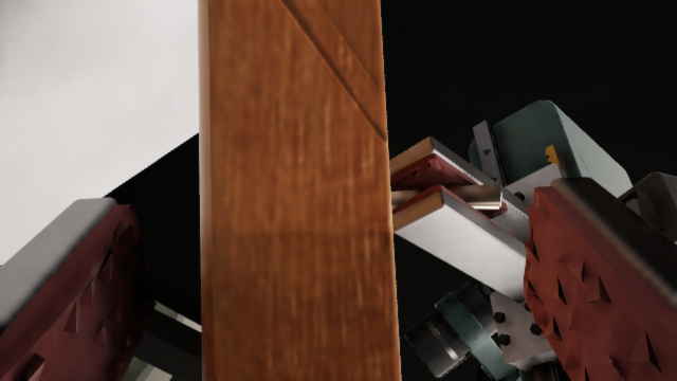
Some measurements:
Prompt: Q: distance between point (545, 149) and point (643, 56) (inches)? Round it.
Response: I'd say 40 inches.

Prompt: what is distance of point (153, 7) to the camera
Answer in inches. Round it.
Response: Estimated at 10 inches.

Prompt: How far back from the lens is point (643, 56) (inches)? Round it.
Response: It's roughly 42 inches from the lens.

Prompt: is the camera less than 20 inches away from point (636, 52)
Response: no

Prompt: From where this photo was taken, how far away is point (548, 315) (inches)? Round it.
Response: I'd estimate 3 inches.

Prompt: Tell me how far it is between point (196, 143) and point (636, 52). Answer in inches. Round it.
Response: Approximately 37 inches.

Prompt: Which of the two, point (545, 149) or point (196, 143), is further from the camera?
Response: Point (196, 143) is the farther one.

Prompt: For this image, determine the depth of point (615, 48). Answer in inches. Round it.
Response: Approximately 42 inches.

